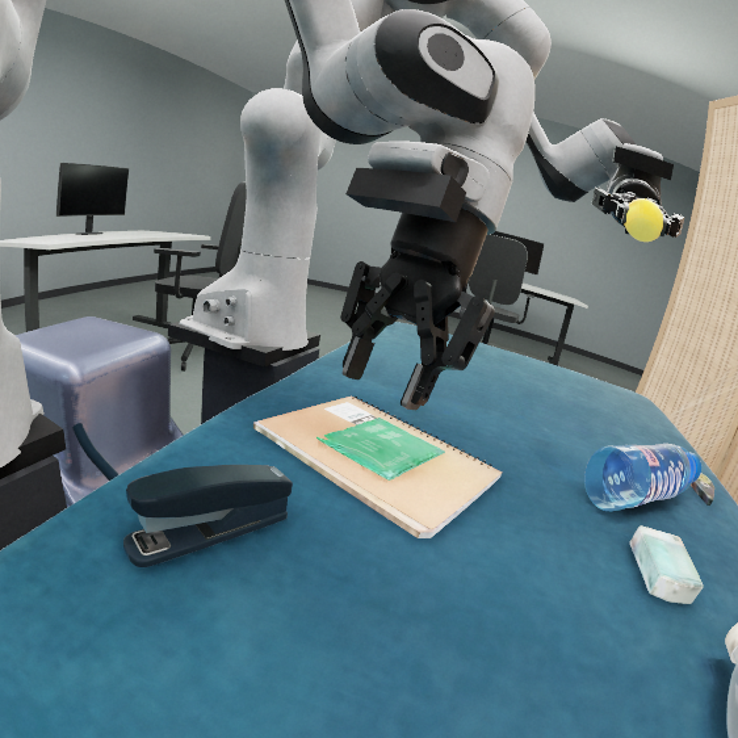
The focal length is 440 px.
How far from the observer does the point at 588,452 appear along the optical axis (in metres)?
0.551

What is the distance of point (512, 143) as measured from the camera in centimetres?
33.4

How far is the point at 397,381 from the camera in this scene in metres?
0.665

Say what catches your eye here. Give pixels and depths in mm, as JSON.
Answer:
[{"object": "green square packet", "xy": [388, 461], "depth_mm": 402}, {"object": "tan spiral notebook", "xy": [430, 483], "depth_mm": 386}, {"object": "blue bottle", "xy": [670, 469], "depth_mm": 409}, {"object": "dark stapler", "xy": [196, 497], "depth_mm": 240}, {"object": "yellow ball", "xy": [649, 213], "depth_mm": 416}]

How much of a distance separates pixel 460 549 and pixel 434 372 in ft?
0.463

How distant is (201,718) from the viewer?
14.7 cm

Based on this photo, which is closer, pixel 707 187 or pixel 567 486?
pixel 567 486

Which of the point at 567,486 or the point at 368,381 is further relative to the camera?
the point at 368,381

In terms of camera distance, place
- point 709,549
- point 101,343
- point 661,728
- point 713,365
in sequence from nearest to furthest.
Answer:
point 661,728 → point 709,549 → point 101,343 → point 713,365

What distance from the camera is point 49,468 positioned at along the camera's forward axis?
29.9 cm

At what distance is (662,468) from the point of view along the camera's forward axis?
40.1 centimetres

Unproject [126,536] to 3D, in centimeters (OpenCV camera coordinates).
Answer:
(-15.6, 10.8, 24.0)

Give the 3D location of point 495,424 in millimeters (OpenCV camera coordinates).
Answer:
(172, 73, 577)

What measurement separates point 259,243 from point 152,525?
47.7 centimetres

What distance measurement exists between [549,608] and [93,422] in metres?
0.527

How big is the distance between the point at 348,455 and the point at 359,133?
30.4 cm

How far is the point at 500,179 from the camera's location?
33.3 cm

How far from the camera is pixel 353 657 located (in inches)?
8.06
